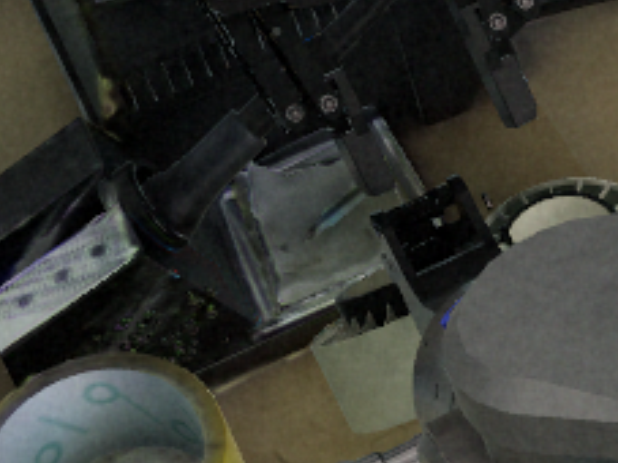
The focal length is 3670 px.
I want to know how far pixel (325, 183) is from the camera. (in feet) 4.2 ft
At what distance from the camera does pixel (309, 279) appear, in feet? 4.1 ft
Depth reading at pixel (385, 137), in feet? 4.2 ft
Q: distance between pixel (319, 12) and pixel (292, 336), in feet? 0.4 ft
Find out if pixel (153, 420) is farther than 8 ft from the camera nope
